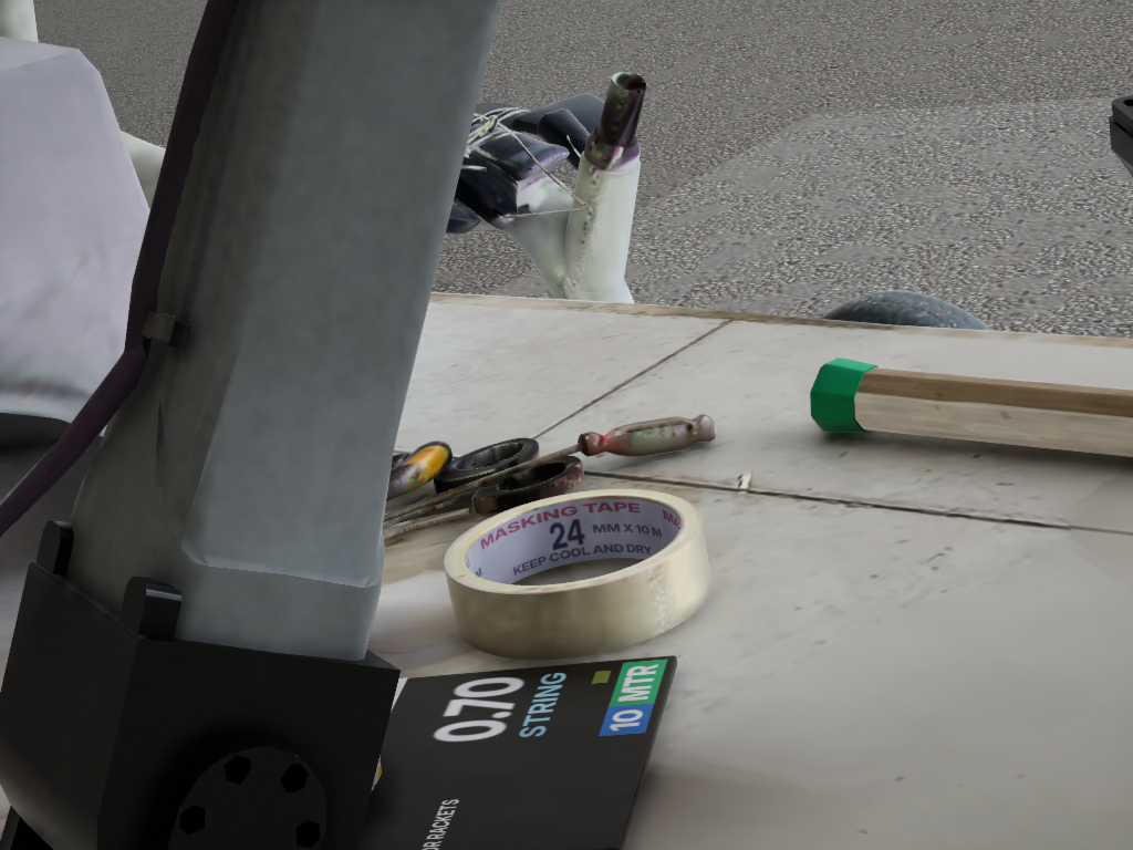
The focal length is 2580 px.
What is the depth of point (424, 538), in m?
1.000
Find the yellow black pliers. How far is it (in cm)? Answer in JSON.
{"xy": [434, 458], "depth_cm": 103.4}
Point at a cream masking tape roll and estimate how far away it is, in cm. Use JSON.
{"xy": [512, 625], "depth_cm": 87.0}
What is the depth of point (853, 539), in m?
0.925
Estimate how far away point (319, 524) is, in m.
0.547
